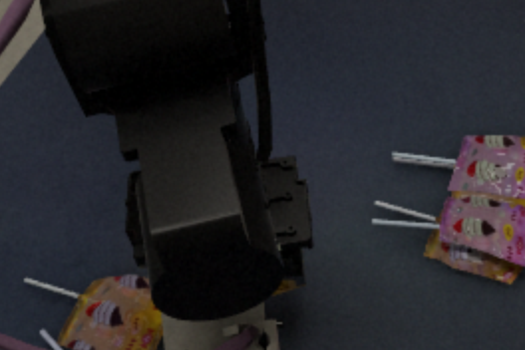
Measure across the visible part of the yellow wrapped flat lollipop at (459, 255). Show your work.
Actual span ≈ 6.3 cm
Edge pixels: (427, 241), (514, 279)
Span in the image = sqrt((514 - 427)^2 + (279 - 241)^2) = 95 px
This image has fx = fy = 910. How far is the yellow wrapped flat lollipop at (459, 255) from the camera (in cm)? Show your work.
Depth = focal length * actual span / span in the image = 910 * 6.3 / 95 = 60.3 cm
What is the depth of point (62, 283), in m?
0.622
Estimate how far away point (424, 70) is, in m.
0.730
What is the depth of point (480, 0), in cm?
77.9
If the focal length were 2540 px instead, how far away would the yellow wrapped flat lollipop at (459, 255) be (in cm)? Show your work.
Depth = focal length * actual span / span in the image = 2540 * 6.3 / 95 = 168.4 cm
